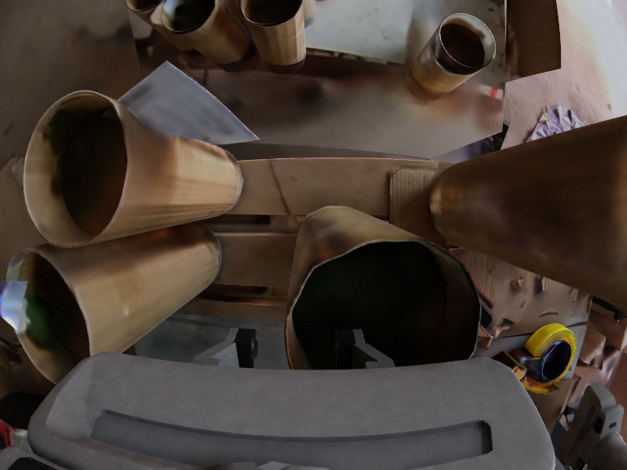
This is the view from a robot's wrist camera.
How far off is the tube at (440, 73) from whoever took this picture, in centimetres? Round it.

53

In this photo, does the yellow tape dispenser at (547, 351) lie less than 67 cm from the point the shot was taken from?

yep

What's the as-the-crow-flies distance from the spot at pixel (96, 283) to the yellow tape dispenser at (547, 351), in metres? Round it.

0.66

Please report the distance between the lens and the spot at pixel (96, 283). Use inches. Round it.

9

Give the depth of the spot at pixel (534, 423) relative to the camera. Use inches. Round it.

3

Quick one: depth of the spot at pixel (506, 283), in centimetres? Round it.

47

